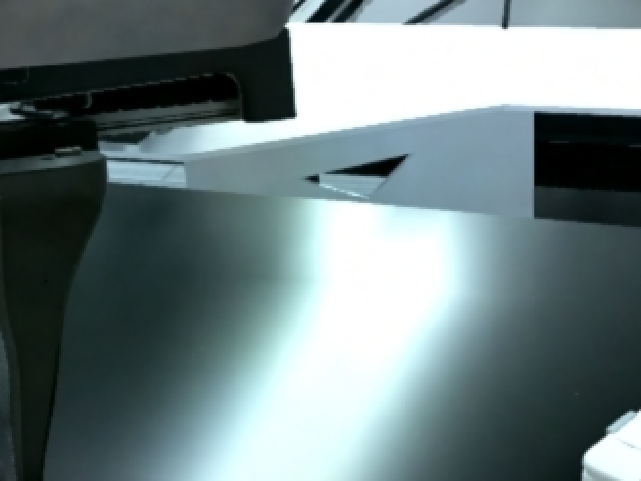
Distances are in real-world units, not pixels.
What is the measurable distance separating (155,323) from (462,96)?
0.824ft

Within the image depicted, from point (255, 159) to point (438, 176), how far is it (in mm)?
103

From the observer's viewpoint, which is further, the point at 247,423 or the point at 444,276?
the point at 444,276

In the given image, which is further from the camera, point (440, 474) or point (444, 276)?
point (444, 276)

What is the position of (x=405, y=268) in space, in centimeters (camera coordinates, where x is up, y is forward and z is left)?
(-1.2, 56.3, -3.7)

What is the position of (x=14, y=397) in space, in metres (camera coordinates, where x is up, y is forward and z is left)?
(-0.032, 0.257, 0.061)

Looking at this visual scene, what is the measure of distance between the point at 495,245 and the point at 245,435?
0.169m

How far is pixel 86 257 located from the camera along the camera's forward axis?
0.595 meters

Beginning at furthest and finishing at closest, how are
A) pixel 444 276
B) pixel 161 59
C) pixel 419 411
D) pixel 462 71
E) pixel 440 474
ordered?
1. pixel 462 71
2. pixel 444 276
3. pixel 419 411
4. pixel 440 474
5. pixel 161 59

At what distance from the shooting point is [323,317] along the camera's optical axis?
531 mm

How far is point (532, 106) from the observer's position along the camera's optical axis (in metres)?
0.690

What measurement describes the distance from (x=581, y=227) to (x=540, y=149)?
0.171 meters

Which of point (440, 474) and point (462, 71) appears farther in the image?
point (462, 71)

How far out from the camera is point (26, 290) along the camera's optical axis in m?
0.250

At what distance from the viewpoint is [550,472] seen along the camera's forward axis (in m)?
0.431

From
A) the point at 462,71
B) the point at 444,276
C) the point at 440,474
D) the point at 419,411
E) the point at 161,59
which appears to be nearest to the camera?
the point at 161,59

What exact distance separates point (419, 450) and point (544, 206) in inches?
26.76

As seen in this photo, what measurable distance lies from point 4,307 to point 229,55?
6.7cm

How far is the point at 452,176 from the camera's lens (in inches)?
27.82

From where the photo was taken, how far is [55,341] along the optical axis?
0.840ft

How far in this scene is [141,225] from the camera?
2.035 ft

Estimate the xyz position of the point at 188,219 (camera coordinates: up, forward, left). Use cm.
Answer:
(1.0, 62.2, 6.4)

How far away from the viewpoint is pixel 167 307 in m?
0.548
